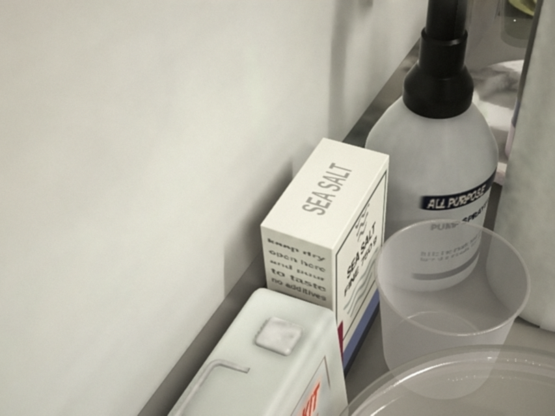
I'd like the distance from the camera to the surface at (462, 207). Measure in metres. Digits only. 0.534
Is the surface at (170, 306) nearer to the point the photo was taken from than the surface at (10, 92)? no
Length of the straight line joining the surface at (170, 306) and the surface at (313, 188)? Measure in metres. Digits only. 0.116
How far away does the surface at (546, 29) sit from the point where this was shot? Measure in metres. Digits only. 0.435
